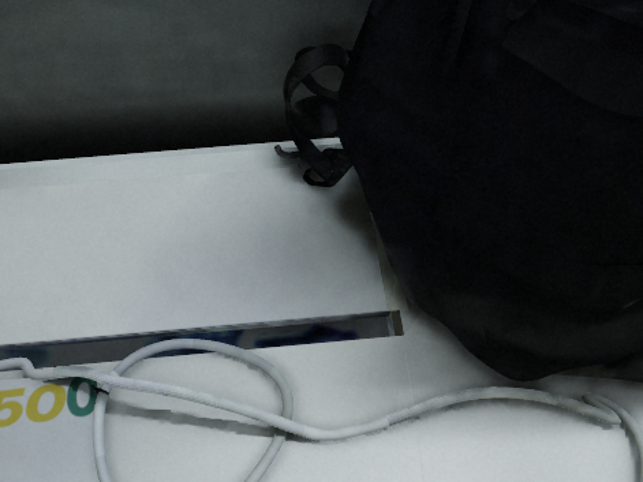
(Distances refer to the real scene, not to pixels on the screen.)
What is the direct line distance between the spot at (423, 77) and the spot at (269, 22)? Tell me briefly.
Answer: roughly 18.0 centimetres
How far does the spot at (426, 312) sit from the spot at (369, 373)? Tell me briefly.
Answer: Around 5.9 centimetres.
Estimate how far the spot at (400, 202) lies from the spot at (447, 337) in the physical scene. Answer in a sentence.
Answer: That's roughly 10.8 centimetres.
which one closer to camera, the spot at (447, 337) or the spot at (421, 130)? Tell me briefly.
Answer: Going with the spot at (421, 130).
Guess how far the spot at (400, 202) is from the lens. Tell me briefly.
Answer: Somewhere near 53.6 centimetres.
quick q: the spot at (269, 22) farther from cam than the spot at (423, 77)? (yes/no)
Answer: yes
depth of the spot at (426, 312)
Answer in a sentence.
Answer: I'd say 55.9 centimetres.
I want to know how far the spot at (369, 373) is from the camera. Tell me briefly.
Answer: Depth: 55.8 centimetres.
